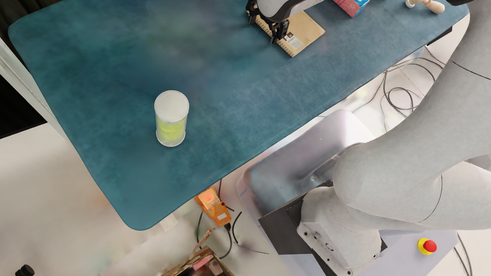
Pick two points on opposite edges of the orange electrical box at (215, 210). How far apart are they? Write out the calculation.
Real span ~ 21.3 cm
Opposite edges: (203, 191), (229, 231)
Span in the image = sqrt((229 - 203)**2 + (231 - 191)**2) = 48 px
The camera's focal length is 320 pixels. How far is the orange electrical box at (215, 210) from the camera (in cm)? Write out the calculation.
Depth = focal length * real span / span in the image = 320 * 21.3 / 48 = 142.0 cm
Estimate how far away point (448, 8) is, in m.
1.114
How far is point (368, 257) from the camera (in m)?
0.729
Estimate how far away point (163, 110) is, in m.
0.712
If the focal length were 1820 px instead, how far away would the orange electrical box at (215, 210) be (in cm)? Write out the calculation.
Depth = focal length * real span / span in the image = 1820 * 21.3 / 48 = 807.6 cm
